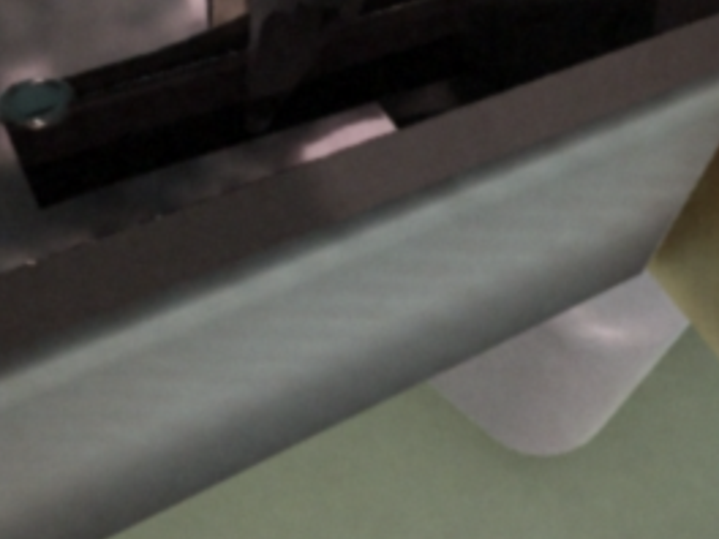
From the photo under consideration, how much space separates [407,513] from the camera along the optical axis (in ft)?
2.178

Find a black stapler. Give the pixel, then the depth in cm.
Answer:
(401, 28), 19.5 cm

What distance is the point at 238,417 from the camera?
0.558 feet

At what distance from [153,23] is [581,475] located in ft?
1.829

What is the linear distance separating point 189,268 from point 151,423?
0.178 feet

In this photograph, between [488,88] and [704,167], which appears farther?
[488,88]

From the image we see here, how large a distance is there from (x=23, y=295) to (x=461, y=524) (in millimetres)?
602

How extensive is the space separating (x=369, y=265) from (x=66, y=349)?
56 millimetres

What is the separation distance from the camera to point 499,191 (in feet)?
0.434

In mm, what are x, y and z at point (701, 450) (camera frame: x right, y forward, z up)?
(292, 705, -154)

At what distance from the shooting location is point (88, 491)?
0.162 m

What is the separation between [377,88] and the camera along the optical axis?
0.206 m

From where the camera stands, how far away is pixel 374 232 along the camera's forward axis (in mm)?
123

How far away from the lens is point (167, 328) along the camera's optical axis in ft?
0.380

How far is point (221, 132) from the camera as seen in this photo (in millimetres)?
194

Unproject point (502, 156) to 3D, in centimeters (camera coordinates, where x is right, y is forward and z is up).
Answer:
(2.2, 12.3, 1.7)
